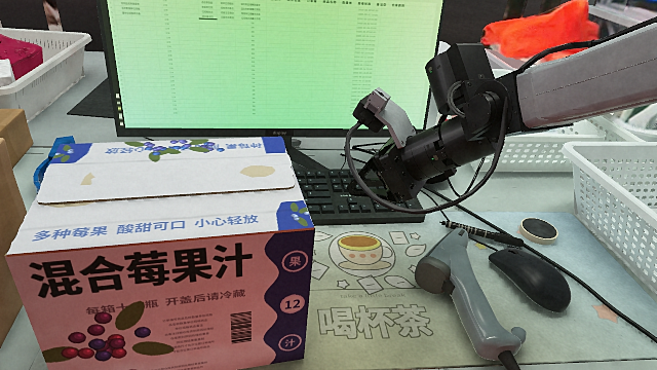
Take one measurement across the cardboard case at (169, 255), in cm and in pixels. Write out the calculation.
True size ~ 25.0 cm
Endpoints: (7, 261), (312, 251)
Apparent size = sqrt((312 - 7)**2 + (261 - 251)**2) = 305 px
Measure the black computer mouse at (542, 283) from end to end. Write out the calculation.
True size ~ 11.4 cm
Endpoints: (505, 248), (567, 306)
Apparent size = sqrt((567 - 505)**2 + (306 - 248)**2) = 85 px
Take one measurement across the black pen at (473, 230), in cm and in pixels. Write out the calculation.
True size ~ 13.3 cm
Endpoints: (439, 222), (523, 243)
Apparent size = sqrt((523 - 439)**2 + (243 - 222)**2) = 87 px
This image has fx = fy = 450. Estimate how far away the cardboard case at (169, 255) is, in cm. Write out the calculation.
Depth = focal length * true size / apparent size = 450 * 25.0 / 305 = 36.9 cm
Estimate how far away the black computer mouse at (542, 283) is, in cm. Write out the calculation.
Depth = focal length * true size / apparent size = 450 * 11.4 / 85 = 60.4 cm
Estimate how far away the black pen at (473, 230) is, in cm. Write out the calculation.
Depth = focal length * true size / apparent size = 450 * 13.3 / 87 = 68.8 cm
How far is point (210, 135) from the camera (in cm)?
78.4
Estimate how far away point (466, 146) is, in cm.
50.3
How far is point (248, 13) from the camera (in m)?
0.708
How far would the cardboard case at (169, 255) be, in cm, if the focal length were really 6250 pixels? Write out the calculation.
Depth = focal length * true size / apparent size = 6250 * 25.0 / 305 = 512.3 cm
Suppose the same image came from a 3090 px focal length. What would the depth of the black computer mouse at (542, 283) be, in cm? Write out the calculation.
Depth = focal length * true size / apparent size = 3090 * 11.4 / 85 = 414.4 cm
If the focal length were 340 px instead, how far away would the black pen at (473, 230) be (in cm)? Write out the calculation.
Depth = focal length * true size / apparent size = 340 * 13.3 / 87 = 52.0 cm
